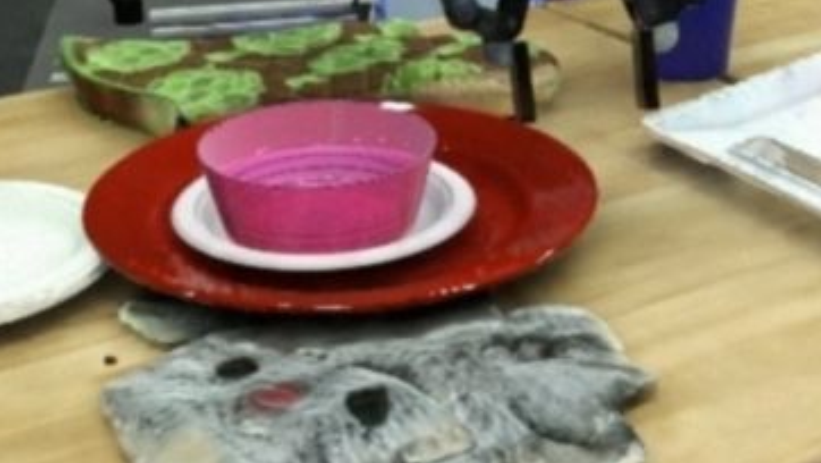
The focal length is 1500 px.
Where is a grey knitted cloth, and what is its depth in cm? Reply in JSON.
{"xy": [359, 409], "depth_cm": 59.3}
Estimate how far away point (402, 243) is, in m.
0.712
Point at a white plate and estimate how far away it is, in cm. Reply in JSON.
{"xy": [445, 203], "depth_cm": 76.8}
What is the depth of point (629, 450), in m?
0.571
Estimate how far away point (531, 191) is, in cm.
77.9
